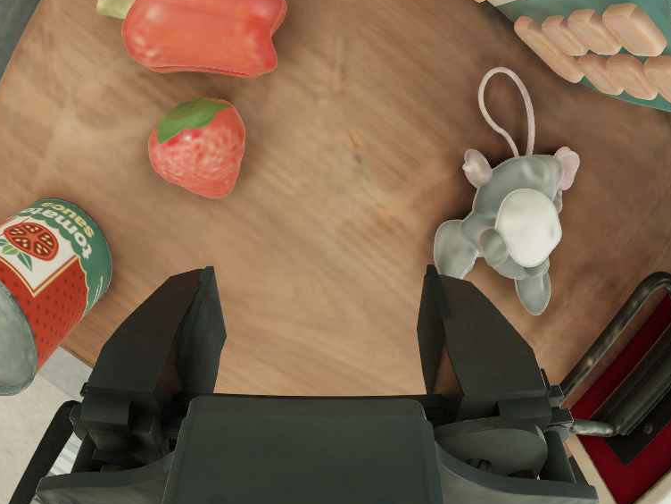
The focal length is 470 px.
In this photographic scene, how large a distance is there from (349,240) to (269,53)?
0.10 m

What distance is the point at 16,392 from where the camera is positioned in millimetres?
158

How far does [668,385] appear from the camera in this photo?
204 millimetres

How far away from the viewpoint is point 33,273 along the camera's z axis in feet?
0.52

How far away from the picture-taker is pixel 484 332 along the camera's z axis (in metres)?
0.09

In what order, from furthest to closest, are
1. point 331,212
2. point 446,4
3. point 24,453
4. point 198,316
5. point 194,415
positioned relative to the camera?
point 24,453 → point 331,212 → point 446,4 → point 198,316 → point 194,415

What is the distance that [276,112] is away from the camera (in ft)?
0.66

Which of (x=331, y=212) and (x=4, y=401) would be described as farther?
(x=4, y=401)

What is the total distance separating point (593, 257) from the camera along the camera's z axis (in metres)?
0.23

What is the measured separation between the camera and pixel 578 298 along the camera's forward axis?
0.784ft

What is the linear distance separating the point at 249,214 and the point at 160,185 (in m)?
0.04

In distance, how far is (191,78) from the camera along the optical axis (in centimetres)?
19.3

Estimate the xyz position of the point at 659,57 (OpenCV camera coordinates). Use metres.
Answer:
(0.094, -0.056, 0.107)

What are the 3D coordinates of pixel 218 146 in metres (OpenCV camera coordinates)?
(-0.043, -0.039, 0.168)

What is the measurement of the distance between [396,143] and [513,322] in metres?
0.12

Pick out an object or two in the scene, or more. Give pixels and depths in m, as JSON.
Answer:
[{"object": "red strawberry", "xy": [197, 139], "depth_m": 0.165}, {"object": "gray plush toy", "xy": [509, 201], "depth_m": 0.182}, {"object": "red bell pepper", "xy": [200, 13], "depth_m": 0.148}]

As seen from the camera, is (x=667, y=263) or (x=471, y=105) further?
(x=667, y=263)

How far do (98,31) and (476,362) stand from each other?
0.21 m
